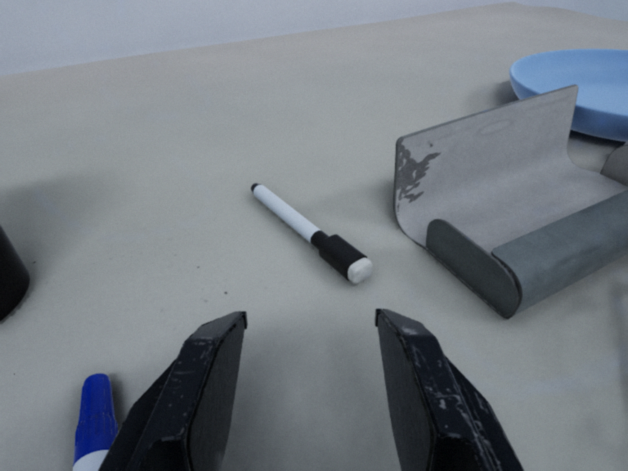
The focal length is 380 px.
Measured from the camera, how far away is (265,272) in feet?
0.662

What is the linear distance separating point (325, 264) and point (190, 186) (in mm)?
129

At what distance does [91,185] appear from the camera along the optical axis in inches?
11.17

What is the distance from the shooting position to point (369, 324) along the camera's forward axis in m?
0.172

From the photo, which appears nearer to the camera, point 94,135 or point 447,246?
point 447,246

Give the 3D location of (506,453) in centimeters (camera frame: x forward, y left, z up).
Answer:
(6.6, -3.4, -3.8)

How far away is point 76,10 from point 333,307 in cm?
61.1

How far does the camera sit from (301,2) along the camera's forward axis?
2.094 ft

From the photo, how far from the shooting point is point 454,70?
46.2cm

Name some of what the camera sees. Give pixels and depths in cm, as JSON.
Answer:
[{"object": "white marker", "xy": [338, 254], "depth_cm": 19.1}, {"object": "grey glasses case", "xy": [512, 253], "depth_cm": 16.3}]

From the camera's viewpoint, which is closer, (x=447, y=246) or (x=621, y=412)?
(x=621, y=412)

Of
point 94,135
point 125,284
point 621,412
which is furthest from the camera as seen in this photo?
point 94,135

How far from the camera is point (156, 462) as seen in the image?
0.206ft

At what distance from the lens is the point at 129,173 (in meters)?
0.295

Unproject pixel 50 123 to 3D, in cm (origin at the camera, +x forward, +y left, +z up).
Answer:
(38.8, 27.0, 11.5)

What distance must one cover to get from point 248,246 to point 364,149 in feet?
0.467

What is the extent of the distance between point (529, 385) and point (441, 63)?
45.0 centimetres

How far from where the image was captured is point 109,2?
54.6 centimetres
